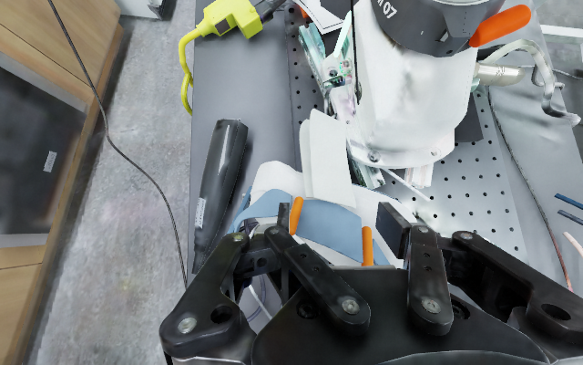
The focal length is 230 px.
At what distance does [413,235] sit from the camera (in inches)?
4.54

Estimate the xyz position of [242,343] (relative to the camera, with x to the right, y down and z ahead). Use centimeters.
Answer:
(-1.5, 4.9, 7.0)

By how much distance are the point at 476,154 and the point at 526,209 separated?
0.106m

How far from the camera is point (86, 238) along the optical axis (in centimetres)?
104.3

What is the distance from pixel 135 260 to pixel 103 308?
22.9cm

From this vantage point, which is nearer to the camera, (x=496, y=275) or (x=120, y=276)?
(x=496, y=275)

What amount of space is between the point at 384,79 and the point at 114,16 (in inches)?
57.41

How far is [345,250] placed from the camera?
184mm

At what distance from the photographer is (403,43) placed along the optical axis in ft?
0.695

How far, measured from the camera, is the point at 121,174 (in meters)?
1.100

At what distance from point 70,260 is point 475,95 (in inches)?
60.07

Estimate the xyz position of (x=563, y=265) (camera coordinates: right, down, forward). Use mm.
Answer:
(358, 110, 299)

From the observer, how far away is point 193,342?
65mm

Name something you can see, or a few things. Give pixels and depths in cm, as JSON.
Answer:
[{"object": "yellow power outlet block", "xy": [237, 11], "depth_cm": 35.5}, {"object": "yellow cord", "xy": [189, 111], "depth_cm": 45.7}]

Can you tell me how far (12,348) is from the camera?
33.03 inches

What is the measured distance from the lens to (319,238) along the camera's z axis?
0.621 feet

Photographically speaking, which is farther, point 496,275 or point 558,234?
point 558,234

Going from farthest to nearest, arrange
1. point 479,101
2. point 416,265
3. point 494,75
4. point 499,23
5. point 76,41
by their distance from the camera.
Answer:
point 76,41, point 479,101, point 494,75, point 499,23, point 416,265
